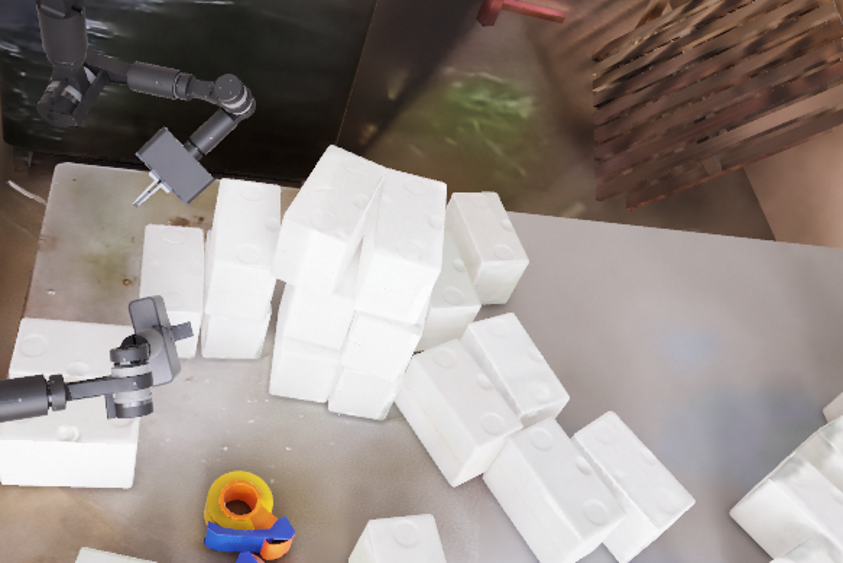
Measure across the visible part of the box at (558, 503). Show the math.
Physical size: about 25.1 cm
Opposite edges: (507, 438), (593, 549)
Apparent size = sqrt((593 - 507)^2 + (549 - 438)^2) = 140 px
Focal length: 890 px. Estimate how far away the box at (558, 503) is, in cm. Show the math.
Depth = focal length * physical size / apparent size = 890 * 25.1 / 140 = 159.6 cm
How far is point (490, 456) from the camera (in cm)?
170.5
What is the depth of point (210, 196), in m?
2.118
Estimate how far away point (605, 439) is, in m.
1.703
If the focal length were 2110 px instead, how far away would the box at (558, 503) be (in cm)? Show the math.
Depth = focal length * physical size / apparent size = 2110 * 25.1 / 140 = 378.3 cm
